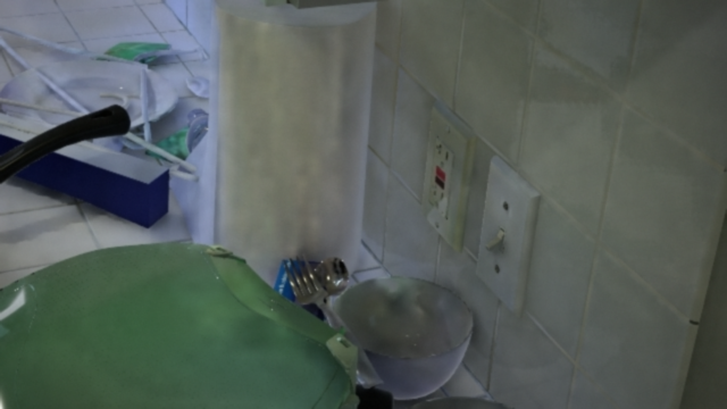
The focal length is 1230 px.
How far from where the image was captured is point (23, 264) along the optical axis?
1221 millimetres

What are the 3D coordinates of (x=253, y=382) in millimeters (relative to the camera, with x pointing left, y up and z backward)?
(62, -101, -703)

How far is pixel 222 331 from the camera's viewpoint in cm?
74.8

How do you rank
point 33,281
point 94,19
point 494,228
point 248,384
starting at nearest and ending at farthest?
point 248,384 < point 33,281 < point 494,228 < point 94,19

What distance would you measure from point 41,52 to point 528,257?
0.93 metres

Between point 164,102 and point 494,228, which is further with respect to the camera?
point 164,102

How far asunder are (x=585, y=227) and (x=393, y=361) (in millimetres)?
216

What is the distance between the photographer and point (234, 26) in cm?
108.3

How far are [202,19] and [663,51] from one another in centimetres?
101.5

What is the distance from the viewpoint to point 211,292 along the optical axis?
0.78 metres

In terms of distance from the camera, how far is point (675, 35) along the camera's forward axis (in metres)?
0.77

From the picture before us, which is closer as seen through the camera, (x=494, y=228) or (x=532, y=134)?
(x=532, y=134)

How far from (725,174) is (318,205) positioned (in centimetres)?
48.1

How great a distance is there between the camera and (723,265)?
780 millimetres

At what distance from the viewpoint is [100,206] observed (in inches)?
51.43

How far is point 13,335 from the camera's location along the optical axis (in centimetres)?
74.7

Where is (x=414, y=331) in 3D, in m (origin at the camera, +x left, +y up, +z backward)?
(-0.047, -0.117, -1.140)

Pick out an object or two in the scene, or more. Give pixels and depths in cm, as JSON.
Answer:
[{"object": "kitchen foil box", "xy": [74, 176], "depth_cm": 130.3}, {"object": "white hanger", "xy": [107, 57], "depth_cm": 162.5}, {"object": "white hangers", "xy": [131, 135], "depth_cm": 140.3}, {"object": "steel spoon", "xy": [325, 274], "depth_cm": 113.0}]
